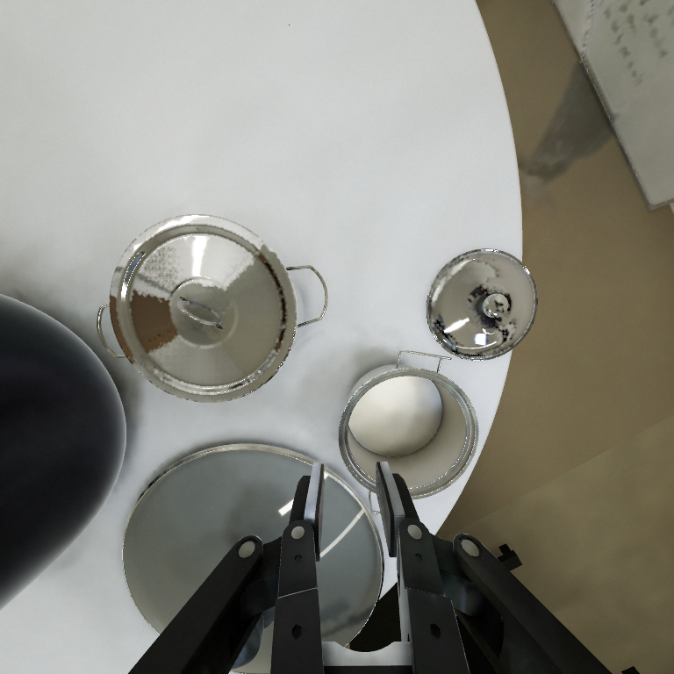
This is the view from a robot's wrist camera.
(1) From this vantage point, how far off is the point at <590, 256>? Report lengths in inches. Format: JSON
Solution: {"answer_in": 34.0}
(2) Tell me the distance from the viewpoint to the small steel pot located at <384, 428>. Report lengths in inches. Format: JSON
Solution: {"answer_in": 7.5}
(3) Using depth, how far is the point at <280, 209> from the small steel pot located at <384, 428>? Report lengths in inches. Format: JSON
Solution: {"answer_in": 8.1}
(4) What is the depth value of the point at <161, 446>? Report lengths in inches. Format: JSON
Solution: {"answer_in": 7.6}
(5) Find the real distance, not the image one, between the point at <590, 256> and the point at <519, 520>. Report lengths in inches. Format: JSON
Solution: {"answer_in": 48.0}
